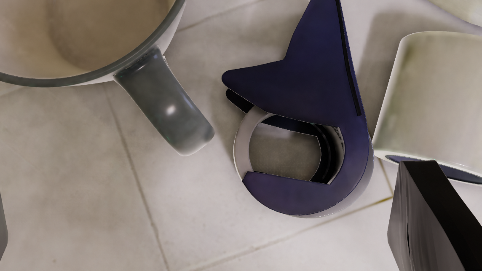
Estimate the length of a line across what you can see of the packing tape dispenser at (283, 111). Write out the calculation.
Physical size ~ 4.5 cm
Endpoints: (241, 121), (360, 95)
Size in pixels = sqrt((360 - 241)**2 + (121 - 95)**2) = 122 px
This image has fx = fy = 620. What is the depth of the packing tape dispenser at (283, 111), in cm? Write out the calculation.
Distance from the camera = focal length * physical size / size in pixels = 620 * 4.5 / 122 = 22.9 cm
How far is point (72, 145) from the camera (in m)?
0.291
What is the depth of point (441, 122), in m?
0.229
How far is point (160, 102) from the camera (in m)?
0.198
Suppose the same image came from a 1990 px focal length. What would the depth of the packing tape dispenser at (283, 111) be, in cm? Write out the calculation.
Distance from the camera = focal length * physical size / size in pixels = 1990 * 4.5 / 122 = 73.4 cm
